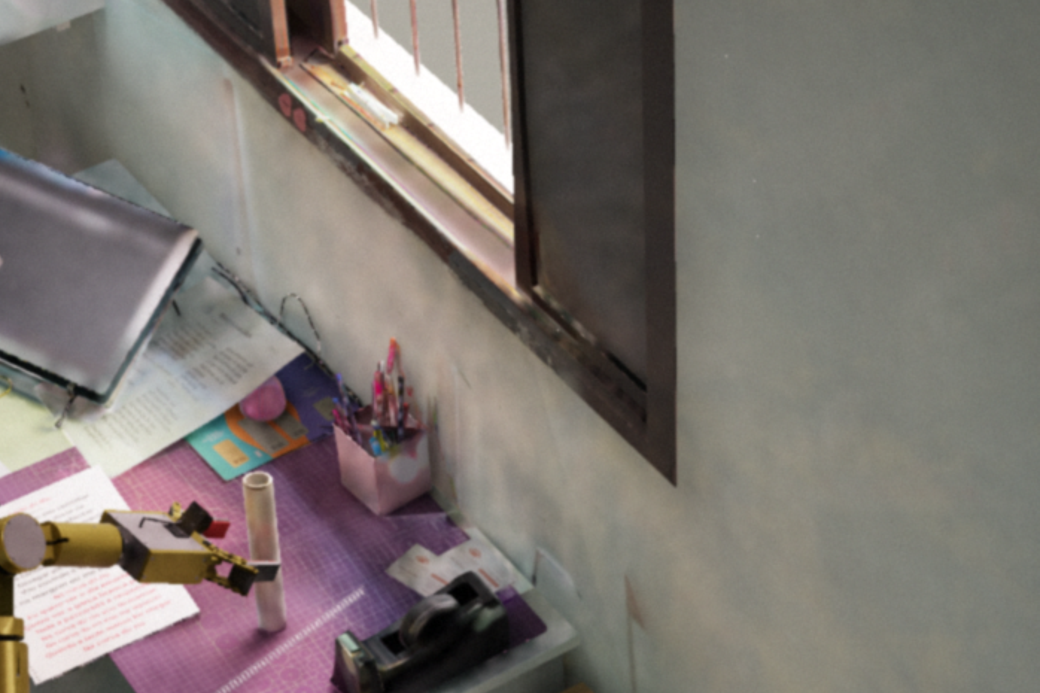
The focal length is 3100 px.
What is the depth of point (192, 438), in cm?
385.9
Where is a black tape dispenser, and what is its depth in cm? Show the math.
Position in the image: (479, 626)
Edge pixels: (333, 687), (502, 605)
Apparent span = √((502 - 333)² + (687 - 605)²) = 188 px
Actual span ≈ 21.3 cm
Distance from the camera = focal length · actual span / apparent span = 3100 · 21.3 / 188 = 351.2 cm
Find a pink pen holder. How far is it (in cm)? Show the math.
Position in the image: (379, 476)
Edge pixels: (339, 465), (427, 453)
Apparent span = √((427 - 339)² + (465 - 453)²) = 89 px
Actual span ≈ 11.1 cm
Distance from the camera = focal length · actual span / apparent span = 3100 · 11.1 / 89 = 386.6 cm
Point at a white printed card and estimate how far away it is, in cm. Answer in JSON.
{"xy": [482, 564], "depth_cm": 367.0}
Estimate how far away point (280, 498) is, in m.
3.78
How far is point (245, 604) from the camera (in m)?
3.64
